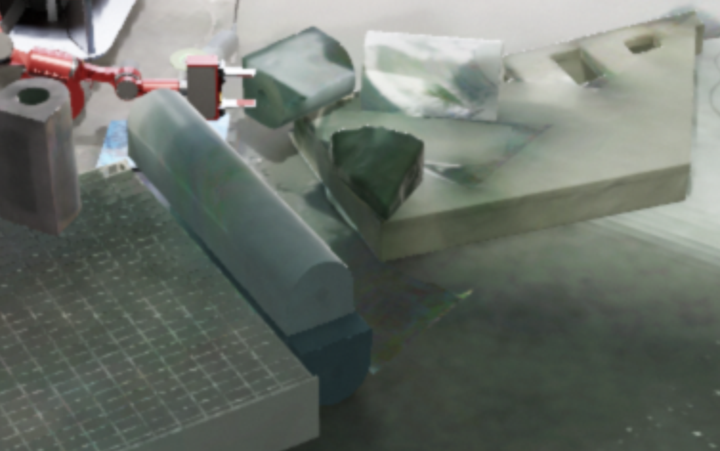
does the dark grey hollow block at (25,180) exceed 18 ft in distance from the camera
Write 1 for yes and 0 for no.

0

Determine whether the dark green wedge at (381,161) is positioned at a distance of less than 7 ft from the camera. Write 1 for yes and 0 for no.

0

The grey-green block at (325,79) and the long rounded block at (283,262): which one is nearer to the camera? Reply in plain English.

The long rounded block is closer to the camera.

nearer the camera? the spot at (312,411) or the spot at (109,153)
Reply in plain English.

Closer: the spot at (312,411)

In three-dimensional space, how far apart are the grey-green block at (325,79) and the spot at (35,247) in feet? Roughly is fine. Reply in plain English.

roughly 3 ft

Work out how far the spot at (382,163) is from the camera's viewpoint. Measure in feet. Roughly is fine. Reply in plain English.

Around 15 ft.

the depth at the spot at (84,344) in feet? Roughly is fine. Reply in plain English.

Approximately 13 ft.

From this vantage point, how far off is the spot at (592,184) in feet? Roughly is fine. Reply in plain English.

That's 15 ft.

